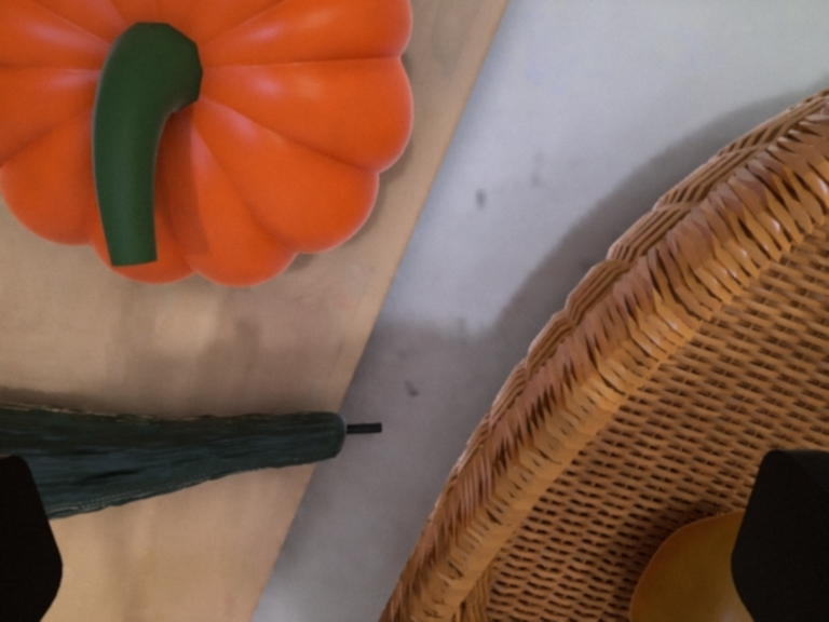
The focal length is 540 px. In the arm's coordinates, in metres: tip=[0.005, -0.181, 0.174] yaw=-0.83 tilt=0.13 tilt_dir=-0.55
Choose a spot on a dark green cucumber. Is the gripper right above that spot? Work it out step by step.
Dark green cucumber: pixel (62, 449)
Going straight down, the gripper lands at: (368, 266)
Gap right in the image ≈ -0.082 m
Gap up in the image ≈ -0.039 m
Image right, in the arm's axes = (cos(yaw), sin(yaw)) = (cos(-0.83), sin(-0.83)) = (0.675, -0.738)
Image up, in the arm's axes = (-sin(yaw), cos(yaw)) = (0.738, 0.675)
Move = gap right × image right + gap up × image up = -0.082 × (0.675, -0.738) + (-0.039) × (0.738, 0.675) = (-0.084, 0.034) m
Target = tip + move = (0.005, -0.181) + (-0.084, 0.034) = (-0.079, -0.147) m
Distance to move = √((-0.084)² + 0.034²) = 0.091 m
Lined up (within 0.02 m)? 0.091 ≥ 0.02, so no
